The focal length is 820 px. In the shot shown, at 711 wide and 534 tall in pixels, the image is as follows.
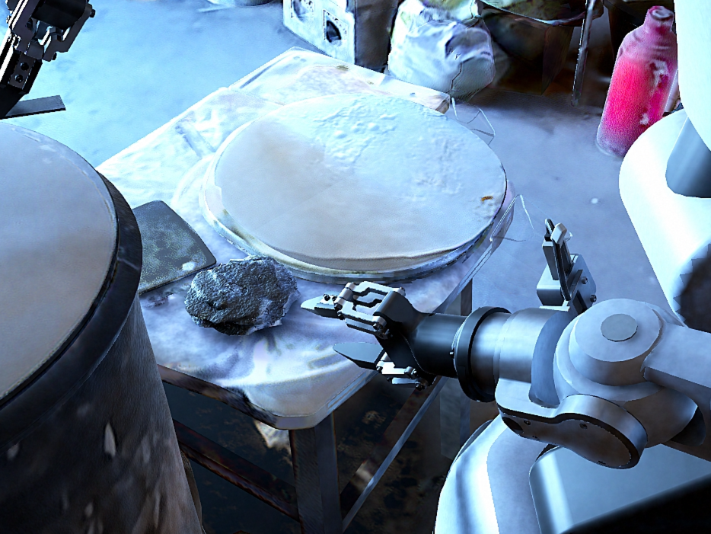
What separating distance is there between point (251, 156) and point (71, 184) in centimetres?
46.9

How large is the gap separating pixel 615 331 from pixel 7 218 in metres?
0.440

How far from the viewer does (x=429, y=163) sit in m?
1.089

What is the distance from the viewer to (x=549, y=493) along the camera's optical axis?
40.26 inches

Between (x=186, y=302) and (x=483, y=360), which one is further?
(x=186, y=302)

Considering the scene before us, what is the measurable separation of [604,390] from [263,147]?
71.1 centimetres

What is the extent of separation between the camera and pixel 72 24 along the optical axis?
0.542 metres

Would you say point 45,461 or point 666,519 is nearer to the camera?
point 45,461

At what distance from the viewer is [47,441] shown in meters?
0.534

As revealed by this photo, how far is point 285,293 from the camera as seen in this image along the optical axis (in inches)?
35.22

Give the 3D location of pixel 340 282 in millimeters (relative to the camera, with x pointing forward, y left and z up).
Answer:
(944, 17, -18)

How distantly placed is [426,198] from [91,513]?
22.83 inches

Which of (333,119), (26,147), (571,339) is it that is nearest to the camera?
(571,339)

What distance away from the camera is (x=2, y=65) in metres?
0.573

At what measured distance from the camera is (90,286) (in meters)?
0.563

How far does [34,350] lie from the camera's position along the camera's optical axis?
0.521 m

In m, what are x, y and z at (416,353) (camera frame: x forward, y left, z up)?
(0.640, -0.048, -0.067)
